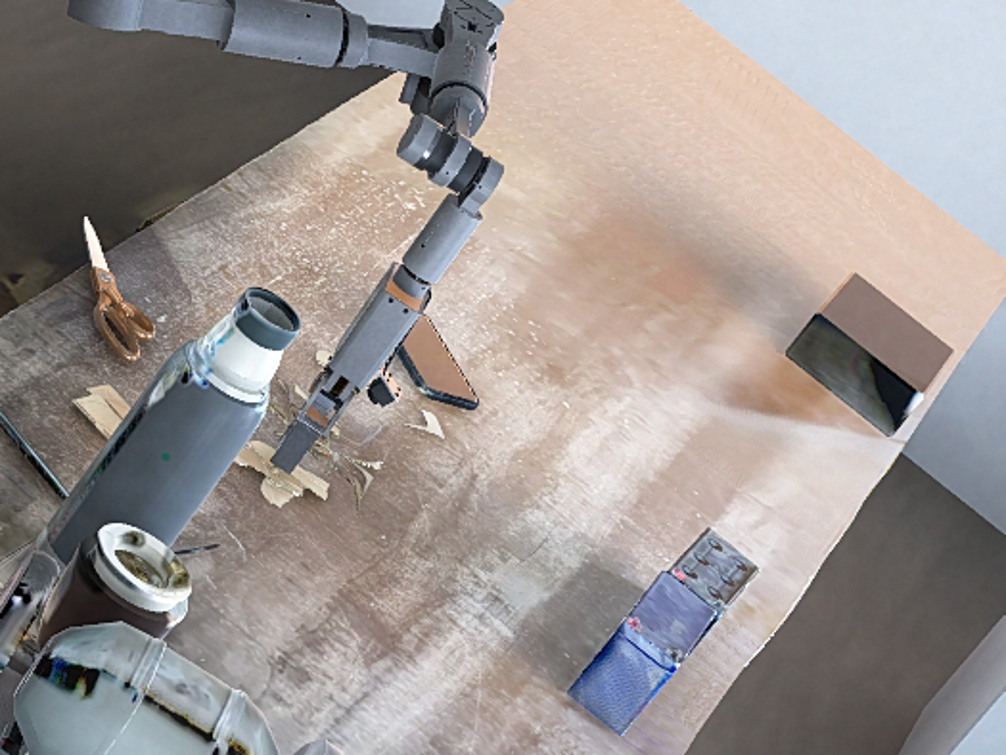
For my lab report, what is the width of the blue battery at (602, 683) (metres)? Reply in plain English. Side to side, the width of the blue battery at (602, 683) is about 0.07m.
i need the depth for the blue battery at (602, 683)
Give it in metres. Reply in plain English. The blue battery at (602, 683) is at a depth of 3.71m.
Find the distance between the scissors at (135, 334) and the pen at (37, 464). Give it in metres. Reply in plain English. The real-world distance between the scissors at (135, 334) and the pen at (37, 464) is approximately 0.34m.
